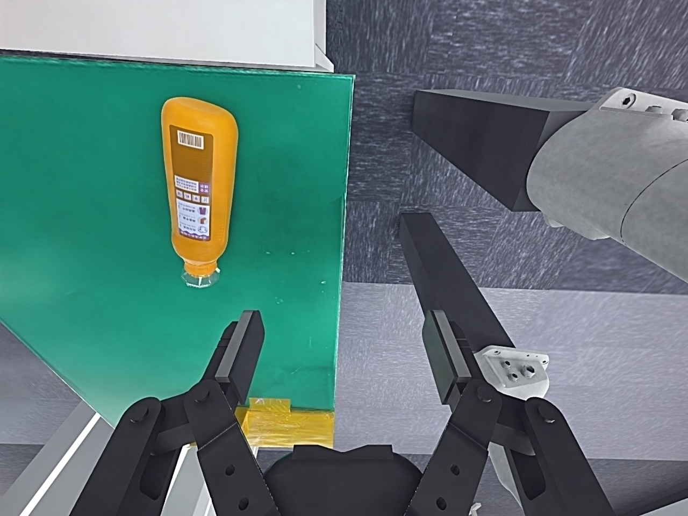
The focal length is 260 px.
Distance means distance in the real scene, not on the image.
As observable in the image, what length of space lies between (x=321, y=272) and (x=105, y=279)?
1.467ft

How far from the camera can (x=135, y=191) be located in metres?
0.425

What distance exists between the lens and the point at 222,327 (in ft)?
2.013

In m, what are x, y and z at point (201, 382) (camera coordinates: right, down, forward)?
(-0.053, 0.046, 0.097)

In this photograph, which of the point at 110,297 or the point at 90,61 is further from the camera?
the point at 110,297

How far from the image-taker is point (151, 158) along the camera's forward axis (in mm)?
396

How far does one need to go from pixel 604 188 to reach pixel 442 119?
527 mm

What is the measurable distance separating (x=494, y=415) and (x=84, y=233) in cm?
65.4

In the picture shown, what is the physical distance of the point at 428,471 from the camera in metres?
0.071

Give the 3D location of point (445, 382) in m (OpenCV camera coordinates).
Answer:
(0.042, 0.052, 0.108)

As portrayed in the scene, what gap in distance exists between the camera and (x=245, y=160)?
1.301 ft

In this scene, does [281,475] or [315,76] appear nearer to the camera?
[281,475]

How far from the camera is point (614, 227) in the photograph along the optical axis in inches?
10.90

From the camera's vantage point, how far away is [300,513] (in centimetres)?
6.8

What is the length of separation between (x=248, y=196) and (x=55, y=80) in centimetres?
27.1

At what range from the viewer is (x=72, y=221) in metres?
0.457

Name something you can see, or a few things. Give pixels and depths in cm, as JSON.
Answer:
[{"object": "orange bottle", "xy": [205, 173], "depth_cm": 33.7}]

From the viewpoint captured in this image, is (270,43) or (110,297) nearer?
(270,43)
